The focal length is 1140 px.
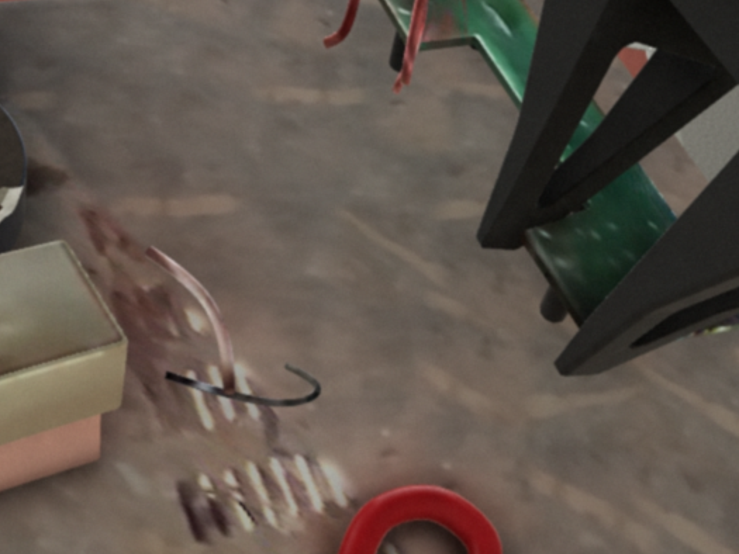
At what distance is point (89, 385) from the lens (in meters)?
0.215

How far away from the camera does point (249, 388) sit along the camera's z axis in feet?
0.874

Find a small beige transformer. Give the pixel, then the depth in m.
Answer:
(47, 363), 0.203 m

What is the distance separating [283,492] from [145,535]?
0.105 feet

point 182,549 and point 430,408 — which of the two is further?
point 430,408

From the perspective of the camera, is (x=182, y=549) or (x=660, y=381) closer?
(x=182, y=549)

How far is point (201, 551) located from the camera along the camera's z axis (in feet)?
0.790

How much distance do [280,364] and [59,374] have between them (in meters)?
0.075

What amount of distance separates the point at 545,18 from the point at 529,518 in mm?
115

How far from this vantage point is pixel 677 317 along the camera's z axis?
23.7cm

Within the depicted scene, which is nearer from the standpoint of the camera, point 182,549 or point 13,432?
point 13,432

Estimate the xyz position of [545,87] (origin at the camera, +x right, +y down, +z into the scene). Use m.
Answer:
(0.035, -0.038, 0.226)

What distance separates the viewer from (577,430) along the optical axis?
28.4 centimetres

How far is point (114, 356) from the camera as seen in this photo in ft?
0.689

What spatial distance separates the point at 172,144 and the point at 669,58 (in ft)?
0.427

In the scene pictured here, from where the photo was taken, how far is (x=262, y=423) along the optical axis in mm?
262

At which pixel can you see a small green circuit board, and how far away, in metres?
[504,23], 0.299 metres

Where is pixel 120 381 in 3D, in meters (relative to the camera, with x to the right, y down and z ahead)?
(-0.048, 0.020, 0.219)

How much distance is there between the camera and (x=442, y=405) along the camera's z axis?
278 mm
